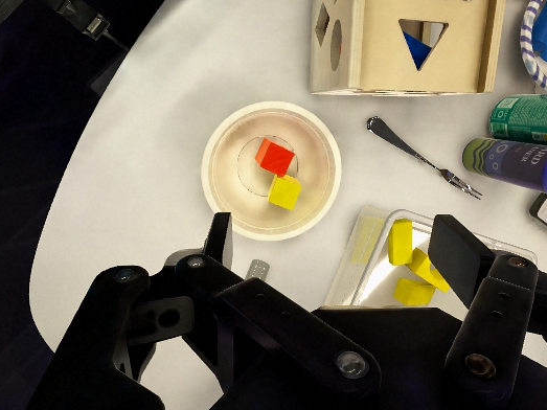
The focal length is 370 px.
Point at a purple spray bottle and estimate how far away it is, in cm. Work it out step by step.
Location: (513, 158)
Edges: (520, 186), (526, 143)
Size in the image = sqrt((526 - 520)^2 + (186 - 143)^2) = 43 px
True size ≈ 4.9 cm
Distance from the camera = focal length * true size / size in the image = 370 * 4.9 / 43 = 42.2 cm
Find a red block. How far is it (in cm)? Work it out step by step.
Location: (268, 150)
Edges: (267, 170), (280, 144)
Size in the image = sqrt((280 - 267)^2 + (170 - 144)^2) = 29 px
True size ≈ 3.0 cm
Distance from the camera = focal length * true size / size in the image = 370 * 3.0 / 29 = 38.3 cm
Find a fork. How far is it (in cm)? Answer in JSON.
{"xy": [384, 132], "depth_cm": 47.9}
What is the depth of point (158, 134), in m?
0.43
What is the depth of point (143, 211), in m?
0.45
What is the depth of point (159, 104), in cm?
42.5
